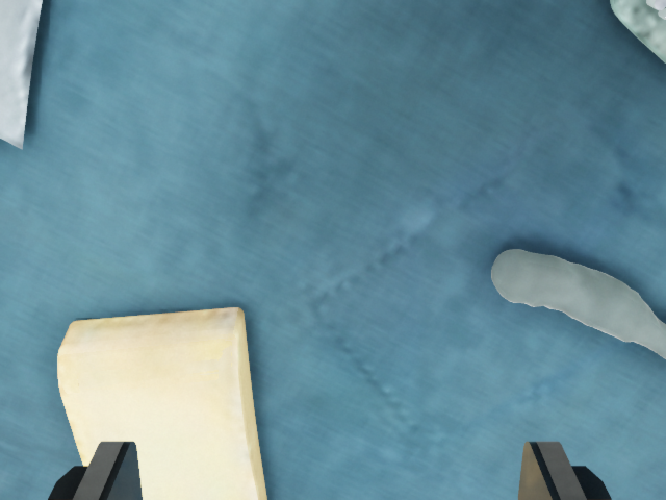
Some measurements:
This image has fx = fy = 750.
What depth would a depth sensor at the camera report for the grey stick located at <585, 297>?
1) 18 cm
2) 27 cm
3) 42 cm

2

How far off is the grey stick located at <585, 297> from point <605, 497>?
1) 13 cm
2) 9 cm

1

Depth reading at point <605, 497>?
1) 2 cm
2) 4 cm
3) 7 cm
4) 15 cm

4

